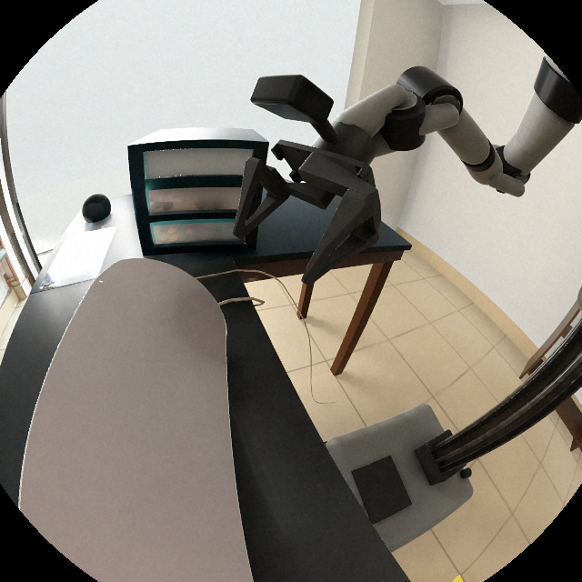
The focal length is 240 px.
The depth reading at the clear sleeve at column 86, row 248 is 39.7 cm.
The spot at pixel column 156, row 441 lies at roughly 11.6 cm from the camera.
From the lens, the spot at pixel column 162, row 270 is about 23.4 cm away.
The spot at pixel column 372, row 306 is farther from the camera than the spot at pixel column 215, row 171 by 46.3 cm.
